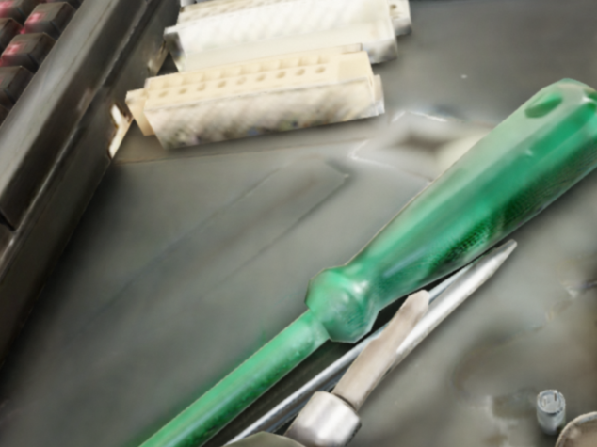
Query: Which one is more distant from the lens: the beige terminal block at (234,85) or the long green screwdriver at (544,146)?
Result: The beige terminal block is farther.
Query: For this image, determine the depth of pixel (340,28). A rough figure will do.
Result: The depth is 28 cm.
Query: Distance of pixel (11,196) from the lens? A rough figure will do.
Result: 24 cm from the camera.
